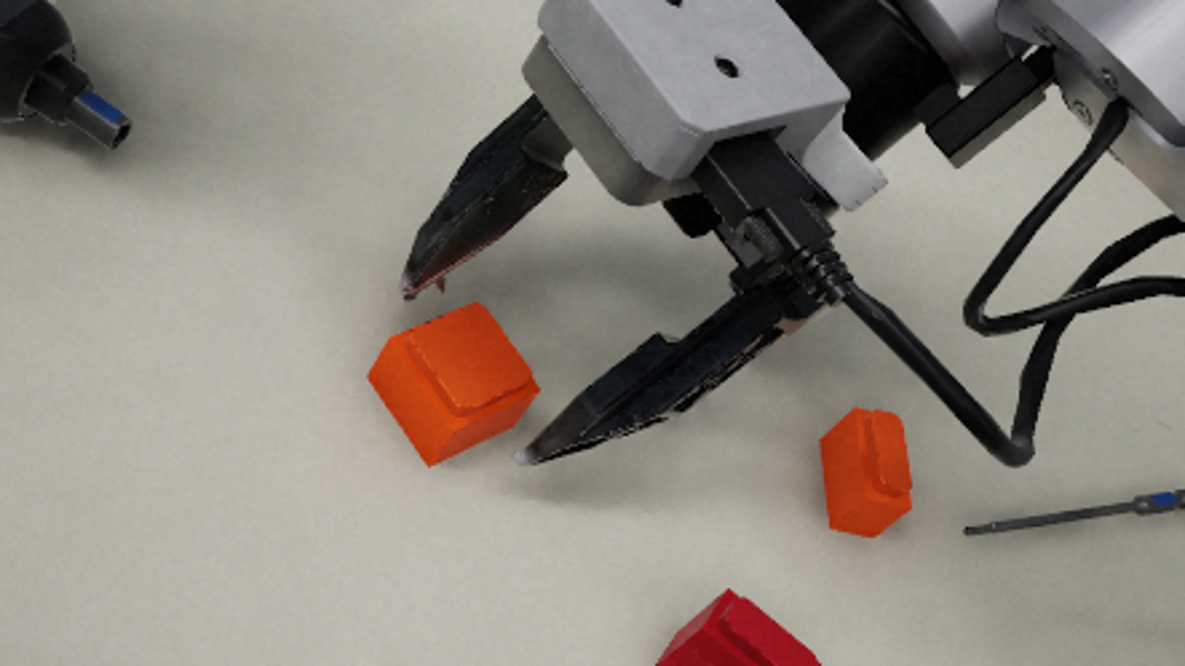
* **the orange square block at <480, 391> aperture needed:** 3.7 cm
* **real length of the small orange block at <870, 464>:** 3.8 cm
